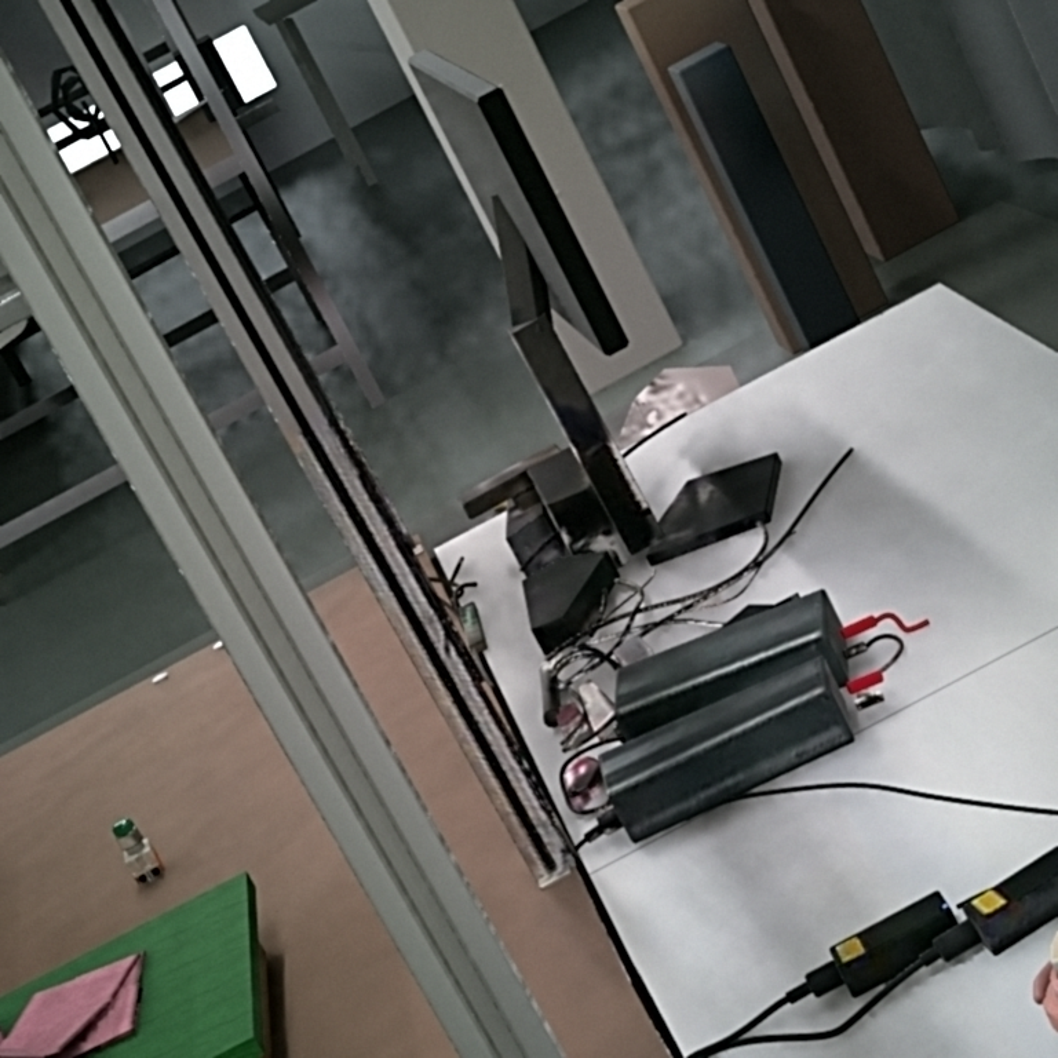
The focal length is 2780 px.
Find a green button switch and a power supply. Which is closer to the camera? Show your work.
Green button switch: pixel (139, 850), depth ~ 304.4 cm
Power supply: pixel (695, 761), depth ~ 253.3 cm
Depths: 253.3 < 304.4
Closer: power supply
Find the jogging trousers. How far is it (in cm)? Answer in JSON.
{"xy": [58, 1028], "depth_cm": 255.0}
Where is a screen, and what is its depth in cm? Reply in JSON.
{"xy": [510, 179], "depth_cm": 294.9}
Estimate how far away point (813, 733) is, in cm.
252.9
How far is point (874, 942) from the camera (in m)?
2.133
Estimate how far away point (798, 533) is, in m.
3.070
